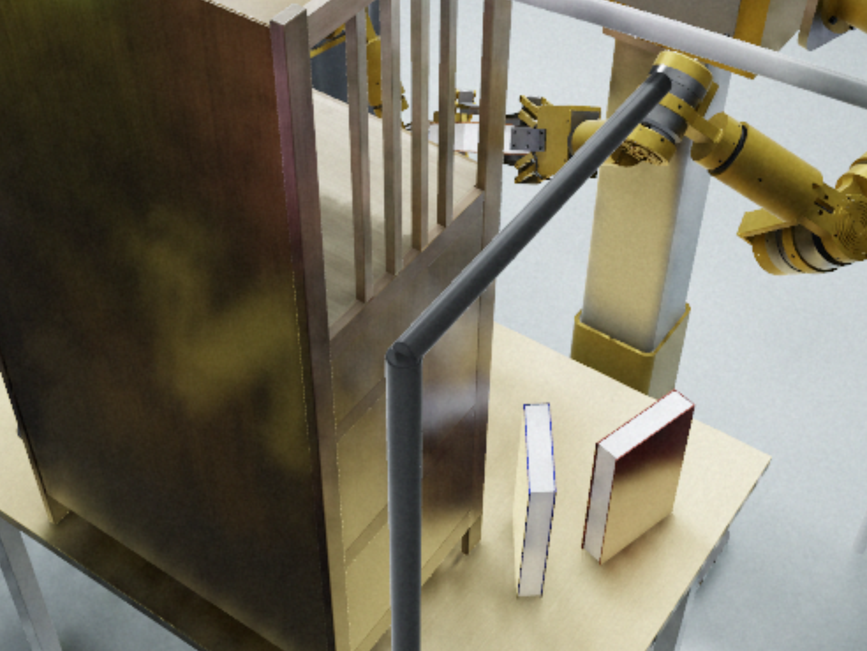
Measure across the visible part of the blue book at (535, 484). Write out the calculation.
Actual span ≈ 29.3 cm
Edges: (525, 596), (544, 402)
Span in pixels = √((544 - 525)² + (596 - 402)²) = 195 px
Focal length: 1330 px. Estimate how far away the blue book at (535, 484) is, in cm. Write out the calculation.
Depth = focal length · actual span / span in pixels = 1330 · 29.3 / 195 = 199.8 cm
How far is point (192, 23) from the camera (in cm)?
111.6
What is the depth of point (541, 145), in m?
1.585
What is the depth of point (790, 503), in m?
2.991
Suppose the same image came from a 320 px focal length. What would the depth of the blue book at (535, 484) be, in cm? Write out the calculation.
Depth = focal length · actual span / span in pixels = 320 · 29.3 / 195 = 48.1 cm
